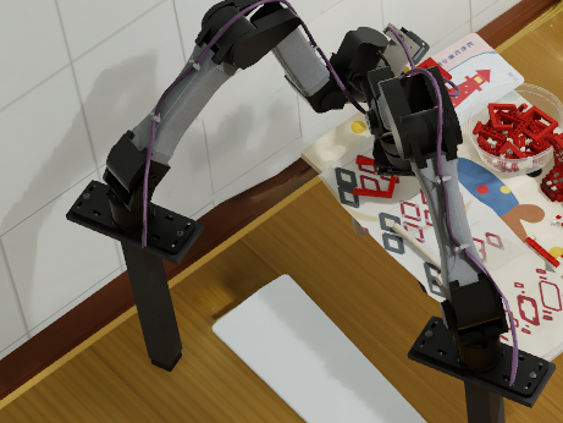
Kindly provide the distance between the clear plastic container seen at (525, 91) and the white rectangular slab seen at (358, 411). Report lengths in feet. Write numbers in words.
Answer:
two feet
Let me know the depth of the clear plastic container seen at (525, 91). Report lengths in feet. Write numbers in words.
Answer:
fifteen feet
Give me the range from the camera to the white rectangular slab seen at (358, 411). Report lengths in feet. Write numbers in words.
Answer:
fifteen feet
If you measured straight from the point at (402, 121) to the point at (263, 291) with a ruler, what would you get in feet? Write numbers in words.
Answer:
three feet
